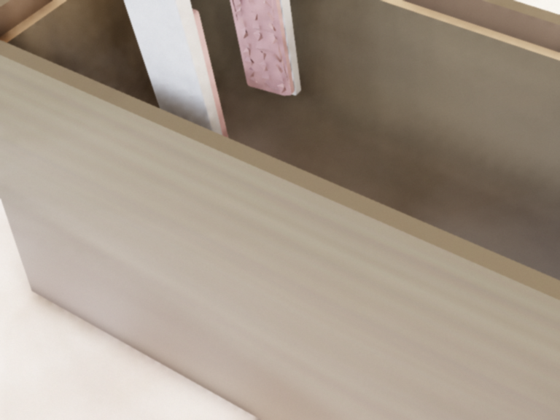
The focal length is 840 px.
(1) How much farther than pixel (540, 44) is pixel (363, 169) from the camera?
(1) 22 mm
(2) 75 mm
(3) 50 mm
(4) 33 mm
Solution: (2) 75 mm
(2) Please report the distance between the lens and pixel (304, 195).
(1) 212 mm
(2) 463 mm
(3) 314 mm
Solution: (1) 212 mm
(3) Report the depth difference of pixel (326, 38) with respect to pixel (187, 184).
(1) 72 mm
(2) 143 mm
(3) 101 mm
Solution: (1) 72 mm
